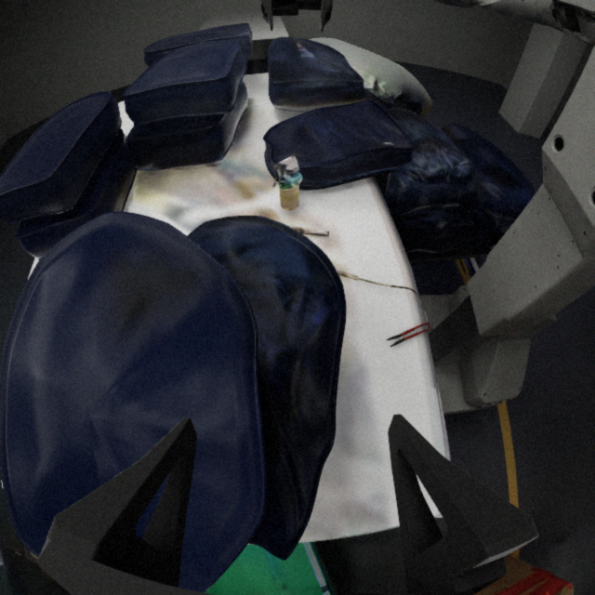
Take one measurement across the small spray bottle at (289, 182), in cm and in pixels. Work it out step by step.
True size ≈ 6.0 cm
Edges: (274, 181), (300, 183)
Apparent size = √((300 − 274)² + (183 − 181)²) = 26 px
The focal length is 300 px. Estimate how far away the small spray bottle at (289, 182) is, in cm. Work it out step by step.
Depth = focal length × true size ÷ apparent size = 300 × 6.0 ÷ 26 = 69.2 cm
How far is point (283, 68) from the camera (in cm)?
83.6
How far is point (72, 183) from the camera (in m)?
0.503
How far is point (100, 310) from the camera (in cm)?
27.0
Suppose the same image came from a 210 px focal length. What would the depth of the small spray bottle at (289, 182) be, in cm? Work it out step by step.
Depth = focal length × true size ÷ apparent size = 210 × 6.0 ÷ 26 = 48.5 cm
